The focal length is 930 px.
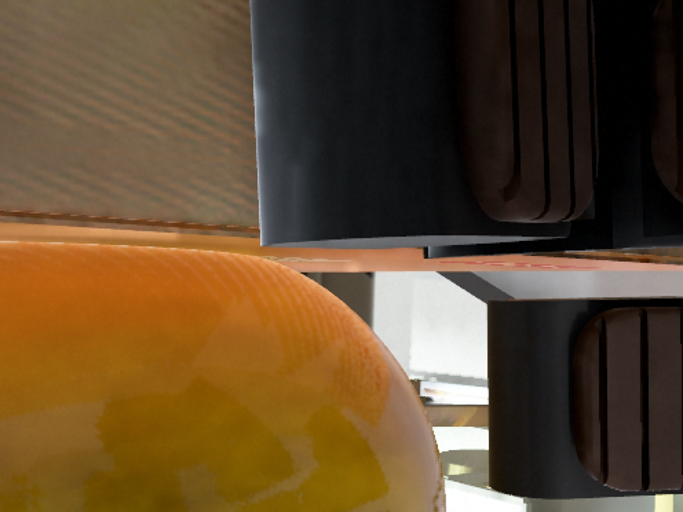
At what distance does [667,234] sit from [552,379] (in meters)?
0.03

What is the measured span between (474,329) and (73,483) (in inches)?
22.05

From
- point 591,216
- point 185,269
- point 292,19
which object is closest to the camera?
point 292,19

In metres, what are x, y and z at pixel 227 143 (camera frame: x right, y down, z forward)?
(-0.010, -0.010, 0.085)

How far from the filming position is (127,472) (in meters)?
0.08

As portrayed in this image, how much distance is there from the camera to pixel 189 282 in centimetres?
9.6

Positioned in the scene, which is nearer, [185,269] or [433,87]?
[433,87]

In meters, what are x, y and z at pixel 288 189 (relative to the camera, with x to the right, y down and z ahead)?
(-0.003, -0.003, 0.047)

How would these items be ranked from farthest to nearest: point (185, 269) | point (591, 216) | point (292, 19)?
1. point (185, 269)
2. point (591, 216)
3. point (292, 19)

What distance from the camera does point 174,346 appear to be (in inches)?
3.45

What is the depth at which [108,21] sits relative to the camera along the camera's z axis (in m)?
0.08

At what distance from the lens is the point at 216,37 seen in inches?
3.32

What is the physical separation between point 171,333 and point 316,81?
0.156ft

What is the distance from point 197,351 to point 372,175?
1.85 inches

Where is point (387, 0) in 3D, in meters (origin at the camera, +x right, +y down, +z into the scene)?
(0.002, -0.012, 0.046)

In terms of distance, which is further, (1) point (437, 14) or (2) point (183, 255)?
(2) point (183, 255)

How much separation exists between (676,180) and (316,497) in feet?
0.14

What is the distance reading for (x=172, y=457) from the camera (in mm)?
81

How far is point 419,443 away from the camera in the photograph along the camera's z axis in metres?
0.11

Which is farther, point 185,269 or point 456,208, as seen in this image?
point 185,269

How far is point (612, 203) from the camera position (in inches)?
2.73

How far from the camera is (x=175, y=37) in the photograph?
8.2 centimetres

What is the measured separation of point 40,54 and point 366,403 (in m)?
0.05
